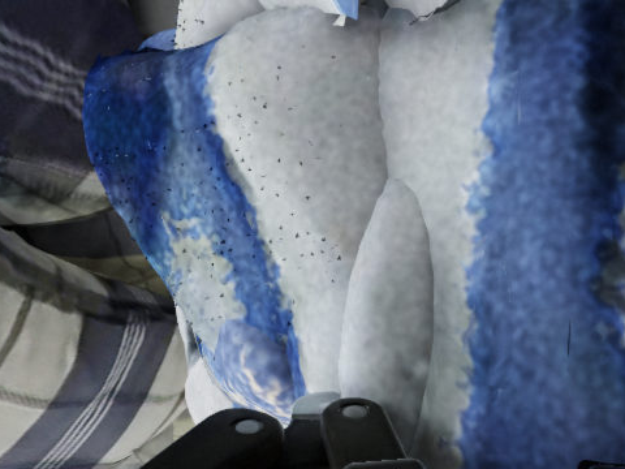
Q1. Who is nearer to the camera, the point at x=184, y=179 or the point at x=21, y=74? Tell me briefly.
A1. I'd say the point at x=184, y=179.

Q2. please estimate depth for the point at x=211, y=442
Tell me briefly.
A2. The camera is 4.4in from the point at x=211, y=442.

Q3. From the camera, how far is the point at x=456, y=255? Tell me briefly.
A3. The point at x=456, y=255 sits about 5.1in away.

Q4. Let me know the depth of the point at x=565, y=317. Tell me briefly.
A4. I'd estimate 4.5in.

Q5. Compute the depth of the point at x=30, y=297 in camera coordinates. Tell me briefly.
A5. That's 23.1in.

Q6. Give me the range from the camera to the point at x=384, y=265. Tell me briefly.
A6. The point at x=384, y=265 sits about 5.3in away.

